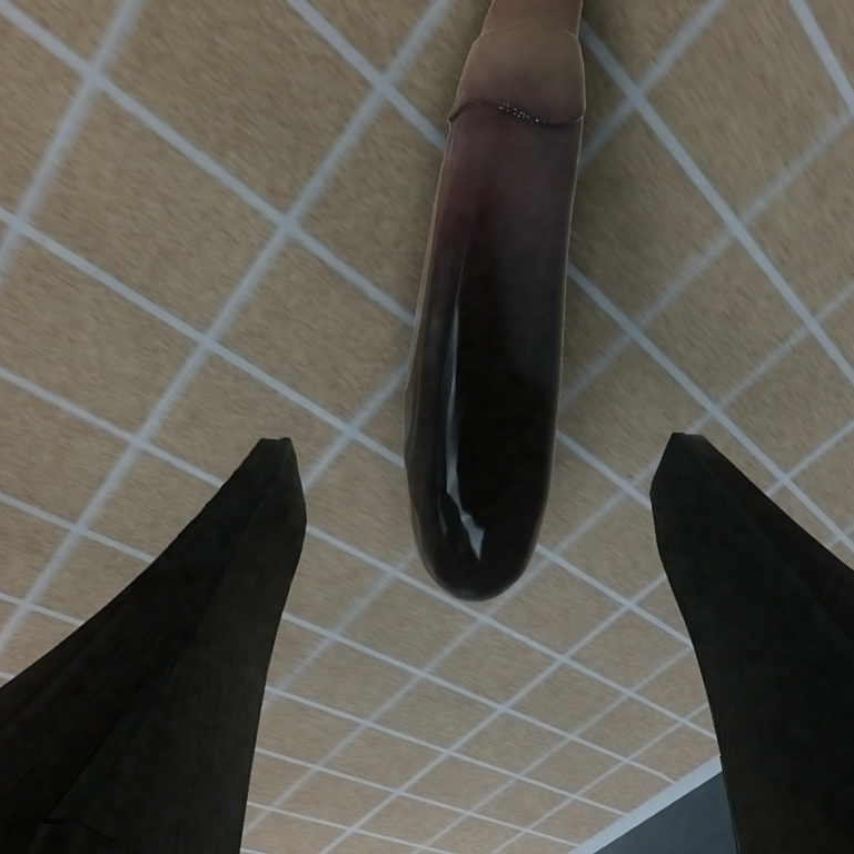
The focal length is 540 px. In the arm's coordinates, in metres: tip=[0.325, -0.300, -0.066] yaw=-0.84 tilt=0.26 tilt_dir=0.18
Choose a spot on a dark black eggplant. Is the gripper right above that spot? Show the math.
Dark black eggplant: pixel (527, 130)
Going straight down, the gripper lands at: (471, 443)
Gap right in the picture: about 0.011 m
Gap up in the picture: about 0.064 m
Picture right, in the arm's axes = (cos(yaw), sin(yaw)) = (cos(-0.84), sin(-0.84)) = (0.667, -0.745)
Picture up, in the arm's axes = (-sin(yaw), cos(yaw)) = (0.745, 0.667)
Move = gap right * picture right + gap up * picture up = 0.011 * (0.667, -0.745) + 0.064 * (0.745, 0.667) = (0.055, 0.034) m
New position = tip + move = (0.325, -0.300) + (0.055, 0.034) = (0.380, -0.266) m
Distance to move = sqrt(0.055^2 + 0.034^2) = 0.065 m
Lined up (within 0.02 m)? 0.065 >= 0.02, so no
